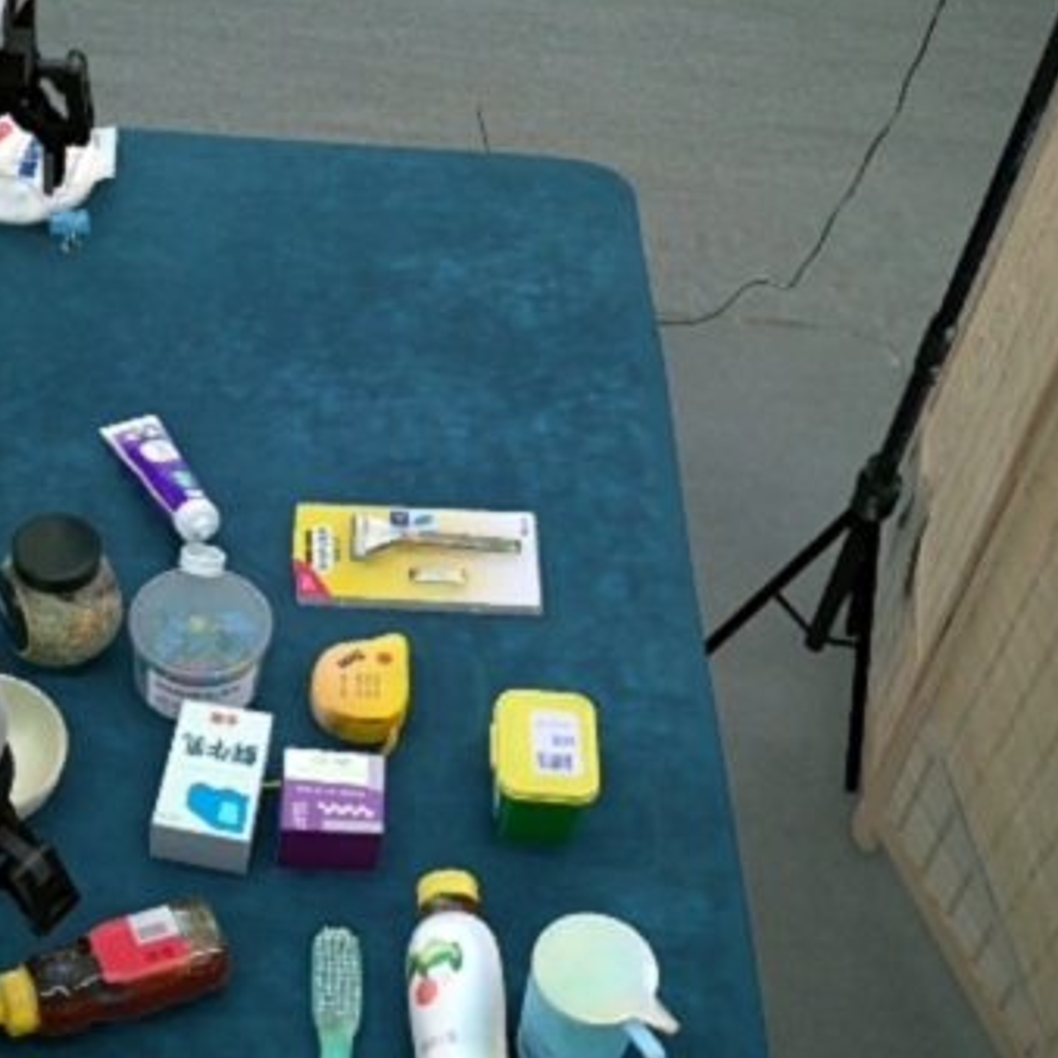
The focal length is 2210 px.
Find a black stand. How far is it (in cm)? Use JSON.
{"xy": [859, 550], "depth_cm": 235.0}
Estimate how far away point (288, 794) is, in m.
1.468
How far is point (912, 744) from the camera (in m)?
2.277
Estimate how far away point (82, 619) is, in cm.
153.6
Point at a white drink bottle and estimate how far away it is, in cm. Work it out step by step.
Location: (466, 972)
Edge pixels: (409, 992), (502, 988)
Size in pixels = sqrt((502 - 409)^2 + (992 - 988)^2) = 93 px
Real size: about 5.8 cm
Depth = focal length * real size / size in pixels = 2210 * 5.8 / 93 = 137.8 cm
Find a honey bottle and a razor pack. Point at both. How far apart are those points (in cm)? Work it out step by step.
Honey bottle: at (188, 931), depth: about 139.1 cm
Razor pack: at (479, 550), depth: about 167.9 cm
Offset in the image plane: about 31.5 cm
Depth offset = 167.9 - 139.1 = 28.8 cm
Total distance = sqrt(offset in the image plane^2 + depth offset^2) = sqrt(31.5^2 + 28.8^2) = 42.7 cm
